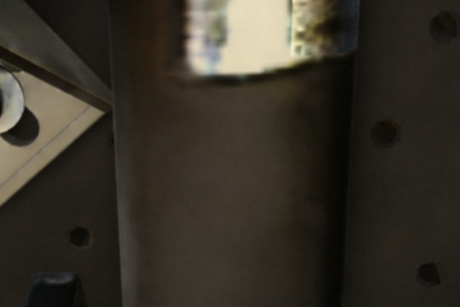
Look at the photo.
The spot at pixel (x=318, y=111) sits 31 mm from the gripper's fingertips.
